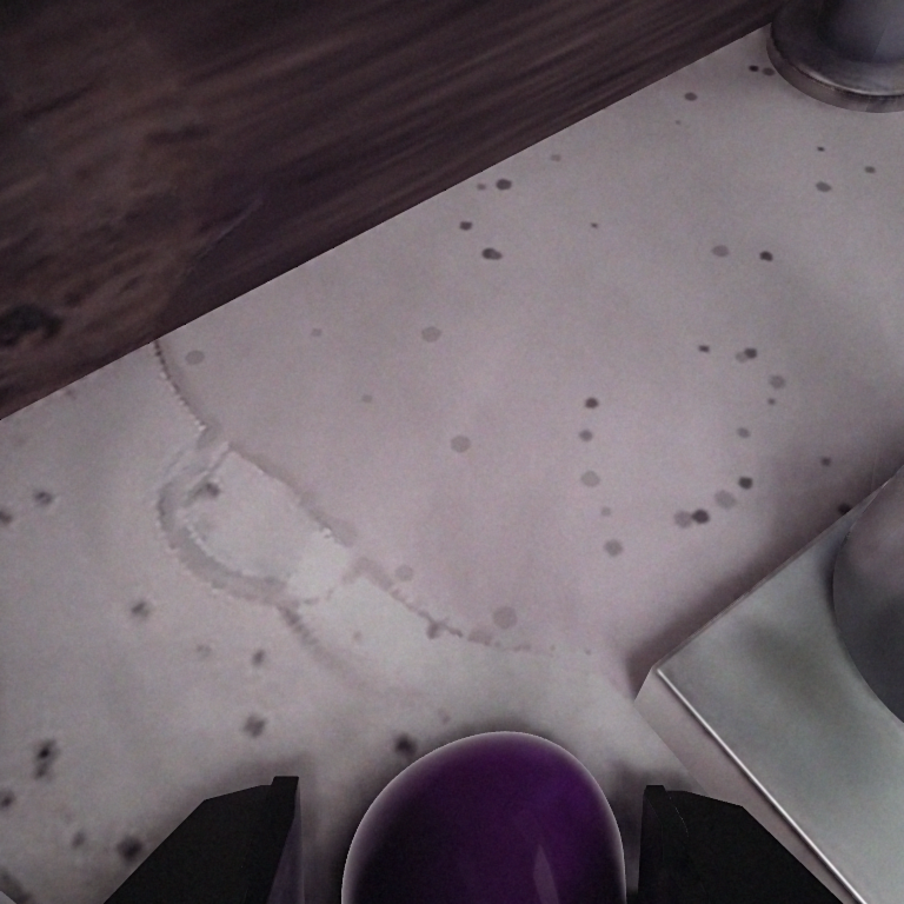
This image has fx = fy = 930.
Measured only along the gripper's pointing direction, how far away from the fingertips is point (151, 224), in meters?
About 0.059 meters
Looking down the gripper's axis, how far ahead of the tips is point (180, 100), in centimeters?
About 4.9 centimeters
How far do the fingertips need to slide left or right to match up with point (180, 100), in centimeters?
4.7 centimeters to the left
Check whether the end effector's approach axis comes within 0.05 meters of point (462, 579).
Yes
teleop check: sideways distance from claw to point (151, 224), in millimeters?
56 millimeters to the left
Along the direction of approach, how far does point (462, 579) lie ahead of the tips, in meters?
About 0.038 meters
